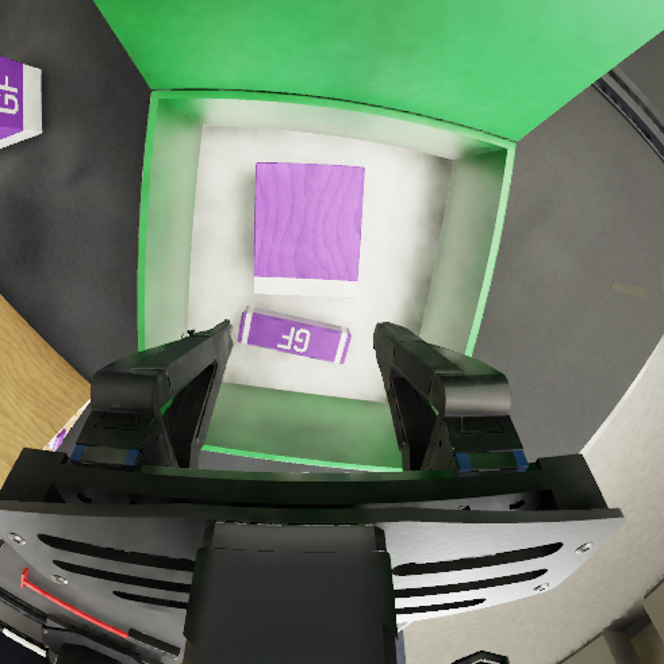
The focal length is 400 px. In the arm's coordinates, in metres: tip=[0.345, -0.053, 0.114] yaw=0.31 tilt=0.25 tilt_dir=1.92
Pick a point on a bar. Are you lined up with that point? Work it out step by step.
Bar: pixel (306, 338)
Where the gripper would land: (306, 292)
Offset right in the image ≈ 0.001 m
Offset up in the image ≈ -0.023 m
Image right, in the arm's axes = (cos(yaw), sin(yaw)) = (cos(0.31), sin(0.31)) = (0.952, 0.305)
Image up, in the arm's axes = (-sin(yaw), cos(yaw)) = (-0.305, 0.952)
Move = offset right × image right + offset up × image up = 0.001 × (0.952, 0.305) + (-0.023) × (-0.305, 0.952) = (0.008, -0.022) m
Target = tip + move = (0.345, -0.053) + (0.008, -0.022) = (0.353, -0.075) m
Distance to move = √(0.008² + (-0.022)²) = 0.023 m
Lined up (within 0.02 m)? 0.023 ≥ 0.02, so no
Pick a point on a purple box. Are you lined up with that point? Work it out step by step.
Purple box: pixel (287, 258)
Where the gripper would land: (306, 292)
Offset right in the image ≈ -0.009 m
Offset up in the image ≈ 0.025 m
Image right, in the arm's axes = (cos(yaw), sin(yaw)) = (cos(0.31), sin(0.31)) = (0.952, 0.305)
Image up, in the arm's axes = (-sin(yaw), cos(yaw)) = (-0.305, 0.952)
Move = offset right × image right + offset up × image up = -0.009 × (0.952, 0.305) + 0.025 × (-0.305, 0.952) = (-0.016, 0.021) m
Target = tip + move = (0.345, -0.053) + (-0.016, 0.021) = (0.329, -0.032) m
Distance to move = √((-0.016)² + 0.021²) = 0.026 m
Lined up (within 0.02 m)? 0.026 ≥ 0.02, so no
